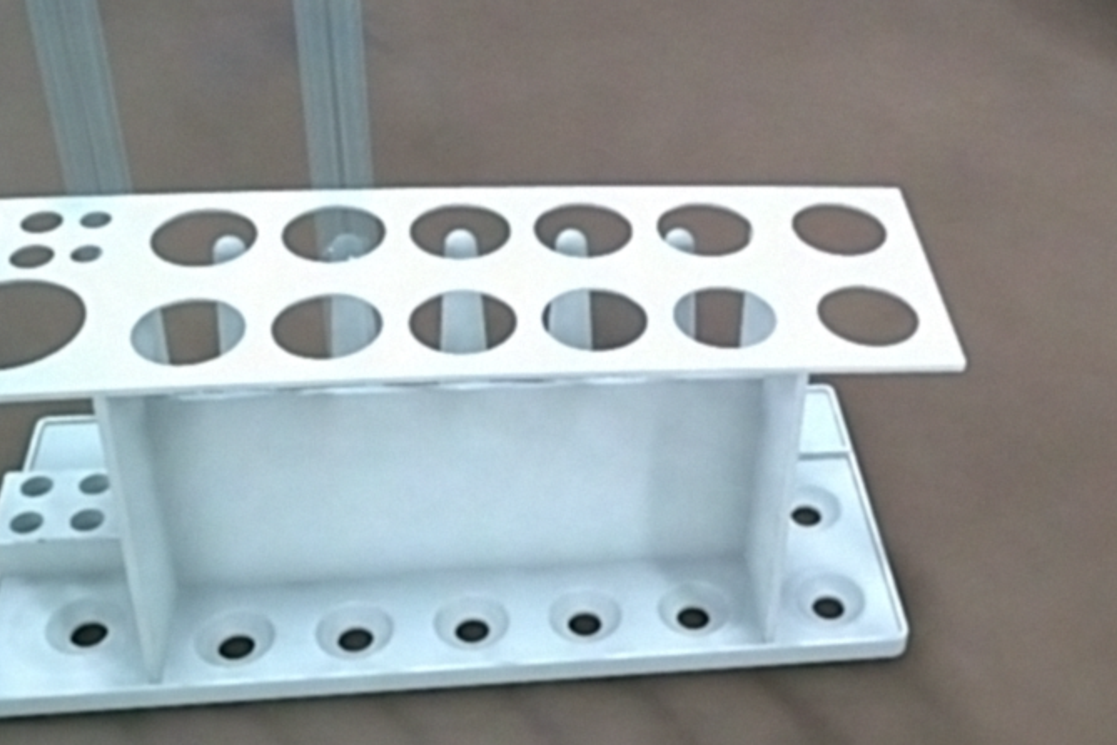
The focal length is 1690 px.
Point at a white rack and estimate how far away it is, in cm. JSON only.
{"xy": [652, 542], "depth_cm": 43.5}
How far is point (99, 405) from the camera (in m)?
0.34
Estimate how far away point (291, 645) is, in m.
0.41
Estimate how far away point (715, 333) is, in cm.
52.8
